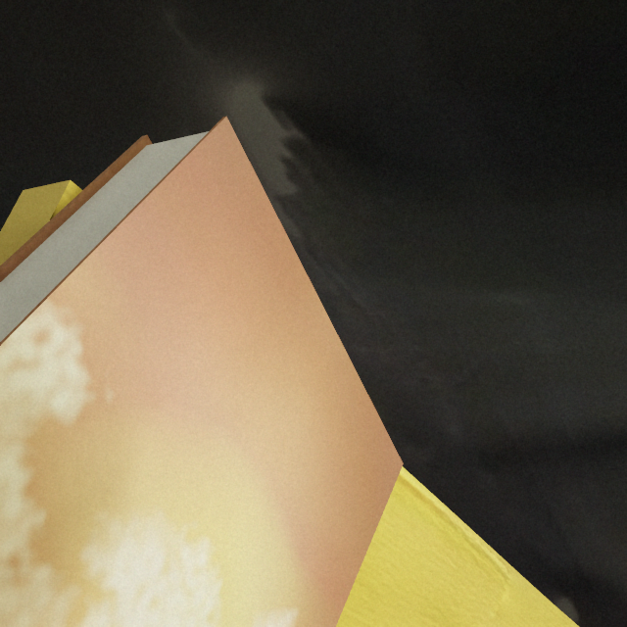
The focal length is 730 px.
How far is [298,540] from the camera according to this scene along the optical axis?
25.5 centimetres

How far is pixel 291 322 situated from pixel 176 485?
0.07m

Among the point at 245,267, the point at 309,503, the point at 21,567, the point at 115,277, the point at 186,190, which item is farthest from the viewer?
the point at 309,503

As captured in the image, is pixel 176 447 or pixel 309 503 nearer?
pixel 176 447

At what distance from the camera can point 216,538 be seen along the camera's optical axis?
0.22m

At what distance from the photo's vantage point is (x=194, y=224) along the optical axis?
21.8cm

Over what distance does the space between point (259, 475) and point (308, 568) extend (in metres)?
0.05

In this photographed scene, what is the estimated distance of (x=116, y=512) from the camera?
189 millimetres

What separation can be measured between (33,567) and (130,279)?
0.07 meters

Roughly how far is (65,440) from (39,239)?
2.64 inches

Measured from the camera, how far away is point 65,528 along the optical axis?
0.18 m

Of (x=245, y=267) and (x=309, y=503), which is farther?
(x=309, y=503)

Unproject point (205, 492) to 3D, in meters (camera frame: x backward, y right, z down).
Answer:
(-0.217, -0.032, 0.053)

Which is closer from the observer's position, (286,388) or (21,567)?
(21,567)

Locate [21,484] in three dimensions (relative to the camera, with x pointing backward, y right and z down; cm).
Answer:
(-16.7, -6.7, 3.9)

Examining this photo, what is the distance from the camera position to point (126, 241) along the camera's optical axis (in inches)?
7.70

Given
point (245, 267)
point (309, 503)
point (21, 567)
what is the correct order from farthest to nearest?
1. point (309, 503)
2. point (245, 267)
3. point (21, 567)

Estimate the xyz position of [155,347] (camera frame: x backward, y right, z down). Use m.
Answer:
(-0.203, -0.044, 0.009)

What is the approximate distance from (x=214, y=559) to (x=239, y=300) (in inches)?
3.16

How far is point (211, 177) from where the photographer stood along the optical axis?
22.4 centimetres

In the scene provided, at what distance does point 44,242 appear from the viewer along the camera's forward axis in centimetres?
21.4

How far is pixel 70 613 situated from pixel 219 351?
0.08 metres

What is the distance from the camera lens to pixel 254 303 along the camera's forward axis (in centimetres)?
24.0
